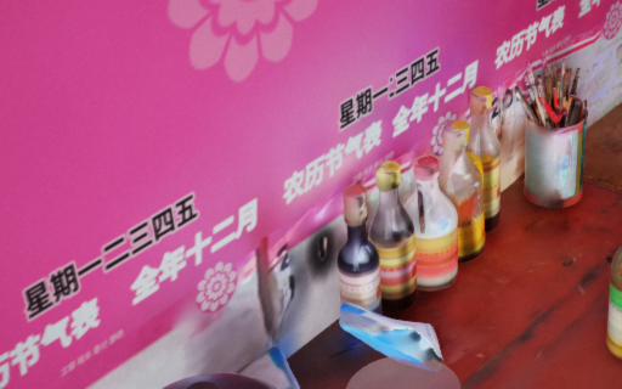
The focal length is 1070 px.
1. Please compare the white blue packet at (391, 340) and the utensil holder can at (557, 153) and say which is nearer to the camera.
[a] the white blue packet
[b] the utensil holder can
[a]
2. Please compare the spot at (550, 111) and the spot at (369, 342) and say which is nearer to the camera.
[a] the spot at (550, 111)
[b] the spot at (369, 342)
[b]
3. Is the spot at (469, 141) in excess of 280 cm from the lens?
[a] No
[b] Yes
[a]
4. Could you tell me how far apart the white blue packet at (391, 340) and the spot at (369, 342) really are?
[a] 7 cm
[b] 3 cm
[b]
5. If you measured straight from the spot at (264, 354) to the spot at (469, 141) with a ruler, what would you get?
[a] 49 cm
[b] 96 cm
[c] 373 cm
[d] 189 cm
[a]
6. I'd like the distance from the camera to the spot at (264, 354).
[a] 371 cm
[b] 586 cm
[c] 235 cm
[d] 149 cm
[d]
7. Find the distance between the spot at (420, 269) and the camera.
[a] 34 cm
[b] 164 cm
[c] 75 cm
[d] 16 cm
[b]
